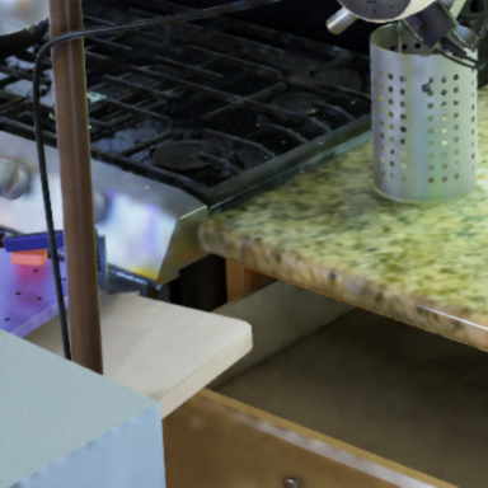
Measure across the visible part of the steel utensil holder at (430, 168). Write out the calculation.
Actual size ≈ 11.8 cm
Opposite edges: (372, 113), (476, 113)
Apparent size = 476 − 372 = 104 px
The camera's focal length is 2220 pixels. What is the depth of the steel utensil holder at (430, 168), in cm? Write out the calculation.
Distance from the camera = focal length × actual size / apparent size = 2220 × 11.8 / 104 = 251.9 cm
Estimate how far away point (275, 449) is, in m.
2.188
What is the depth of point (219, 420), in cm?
222.4
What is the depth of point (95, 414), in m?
0.410
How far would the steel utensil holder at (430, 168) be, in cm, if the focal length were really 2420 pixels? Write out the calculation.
Distance from the camera = focal length × actual size / apparent size = 2420 × 11.8 / 104 = 274.6 cm
